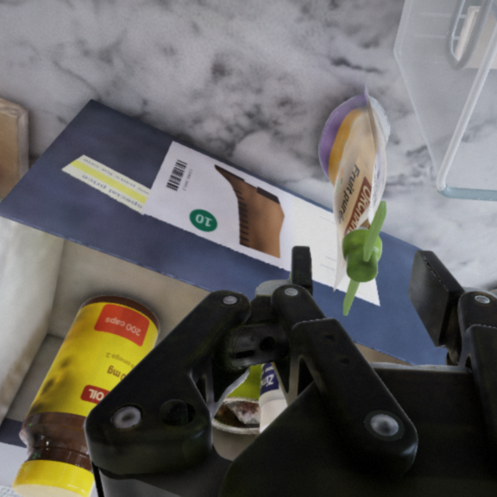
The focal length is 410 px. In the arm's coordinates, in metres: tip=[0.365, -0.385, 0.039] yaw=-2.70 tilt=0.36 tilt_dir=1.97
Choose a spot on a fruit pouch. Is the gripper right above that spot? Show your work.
Fruit pouch: pixel (350, 158)
Spot straight below the gripper: (355, 250)
Error right in the image: about 0.000 m
Error up in the image: about 0.013 m
Image right, in the arm's axes = (cos(yaw), sin(yaw)) = (cos(-2.70), sin(-2.70)) = (-0.904, -0.427)
Image up, in the arm's axes = (-sin(yaw), cos(yaw)) = (0.427, -0.904)
Move = error right * image right + error up * image up = 0.000 * (-0.904, -0.427) + 0.013 * (0.427, -0.904) = (0.006, -0.012) m
New position = tip + move = (0.365, -0.385) + (0.006, -0.012) = (0.371, -0.397) m
Length of the move = sqrt(0.006^2 + (-0.012)^2) = 0.013 m
Lined up (within 0.02 m)? 0.013 < 0.02, so yes
